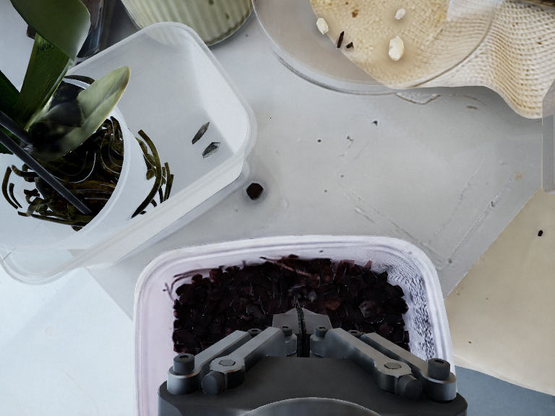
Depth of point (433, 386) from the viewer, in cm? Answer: 11.4 centimeters
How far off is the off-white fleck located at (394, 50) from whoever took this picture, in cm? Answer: 34.5 centimeters
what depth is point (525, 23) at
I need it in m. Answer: 0.352 meters
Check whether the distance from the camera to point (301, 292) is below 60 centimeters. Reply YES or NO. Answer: YES
